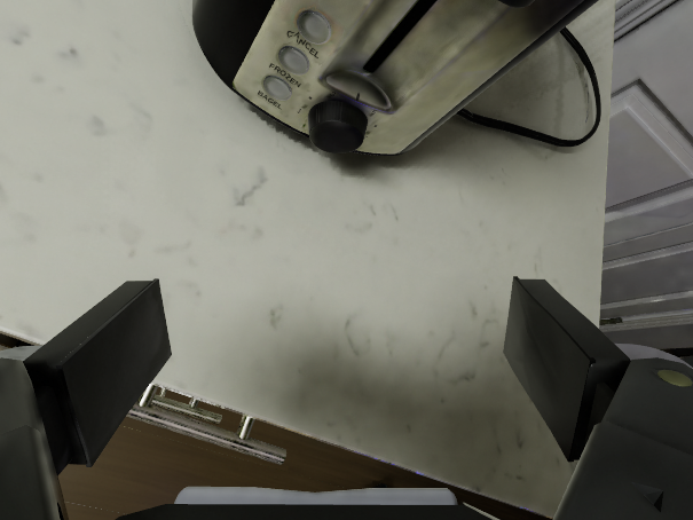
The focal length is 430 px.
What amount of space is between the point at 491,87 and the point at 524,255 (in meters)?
0.145

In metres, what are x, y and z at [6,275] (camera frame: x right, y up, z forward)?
(-0.131, -0.006, 0.167)

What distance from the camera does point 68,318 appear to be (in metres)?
0.174

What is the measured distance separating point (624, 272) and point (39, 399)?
132.4 cm

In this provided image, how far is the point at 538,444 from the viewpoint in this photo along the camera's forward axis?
0.939 ft

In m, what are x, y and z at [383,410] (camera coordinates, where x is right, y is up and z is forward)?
(0.020, -0.082, 0.234)

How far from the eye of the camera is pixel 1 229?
0.557 ft

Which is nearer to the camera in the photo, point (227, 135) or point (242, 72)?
point (242, 72)

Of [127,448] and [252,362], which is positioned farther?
[127,448]

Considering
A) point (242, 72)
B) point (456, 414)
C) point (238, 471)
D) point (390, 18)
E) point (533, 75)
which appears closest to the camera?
point (390, 18)

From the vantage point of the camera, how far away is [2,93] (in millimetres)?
180

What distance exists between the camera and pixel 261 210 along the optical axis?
0.742 ft

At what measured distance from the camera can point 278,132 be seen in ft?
0.795

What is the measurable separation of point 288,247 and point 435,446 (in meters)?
0.141

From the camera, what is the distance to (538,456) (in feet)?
0.931

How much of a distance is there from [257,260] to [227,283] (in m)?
0.019

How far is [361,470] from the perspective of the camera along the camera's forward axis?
119.5 cm
